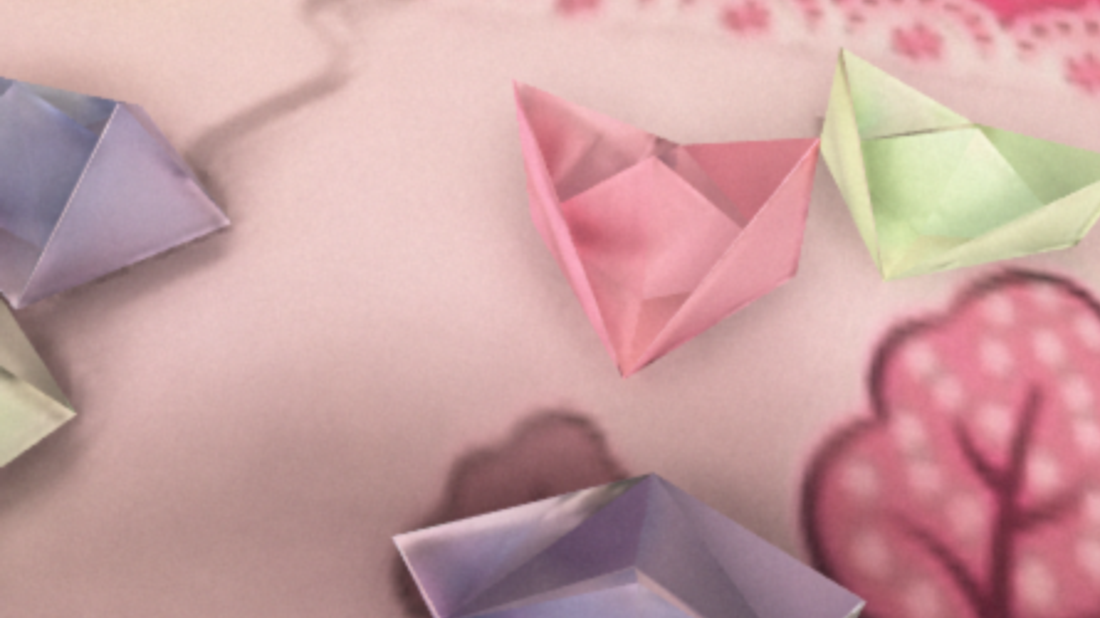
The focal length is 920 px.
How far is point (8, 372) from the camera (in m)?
0.128
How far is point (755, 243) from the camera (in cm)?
14.7
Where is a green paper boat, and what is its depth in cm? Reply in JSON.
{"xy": [920, 181], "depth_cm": 17.1}
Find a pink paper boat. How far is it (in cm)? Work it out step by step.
Pixel: (705, 223)
Edge pixels: (534, 222), (795, 273)
Span in pixels = sqrt((795 - 534)^2 + (273 - 222)^2) = 266 px
Real span ≈ 4.7 cm
Depth = focal length * real span / span in pixels = 920 * 4.7 / 266 = 16.3 cm
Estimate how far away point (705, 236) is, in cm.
15.5
